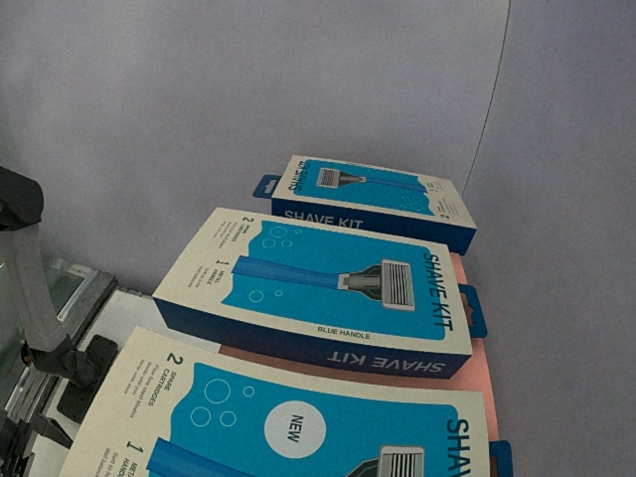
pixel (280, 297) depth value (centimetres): 16.1
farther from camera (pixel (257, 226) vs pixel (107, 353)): pixel (107, 353)
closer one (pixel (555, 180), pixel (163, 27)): pixel (555, 180)
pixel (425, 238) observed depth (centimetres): 25.3
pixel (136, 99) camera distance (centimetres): 35.6
